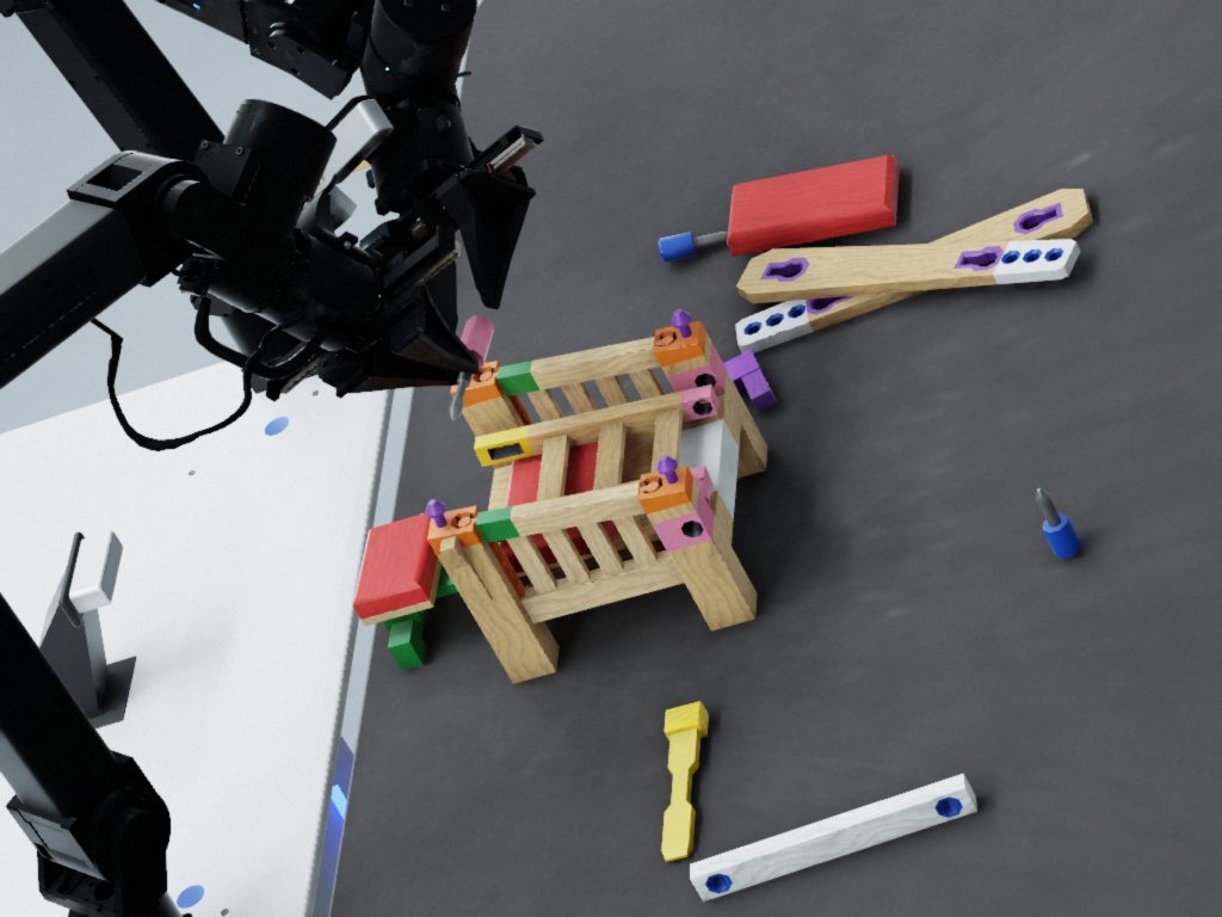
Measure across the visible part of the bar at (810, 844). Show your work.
Real span ~ 17.4 cm
Edge pixels: (693, 883), (972, 791)
Span in the image = sqrt((972 - 693)**2 + (883 - 791)**2) = 294 px
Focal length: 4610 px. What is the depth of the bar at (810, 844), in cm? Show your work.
Depth = focal length * real span / span in the image = 4610 * 17.4 / 294 = 272.8 cm
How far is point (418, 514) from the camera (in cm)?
311.3
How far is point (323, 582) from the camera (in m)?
3.077
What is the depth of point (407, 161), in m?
2.896
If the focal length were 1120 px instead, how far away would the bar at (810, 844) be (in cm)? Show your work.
Depth = focal length * real span / span in the image = 1120 * 17.4 / 294 = 66.3 cm
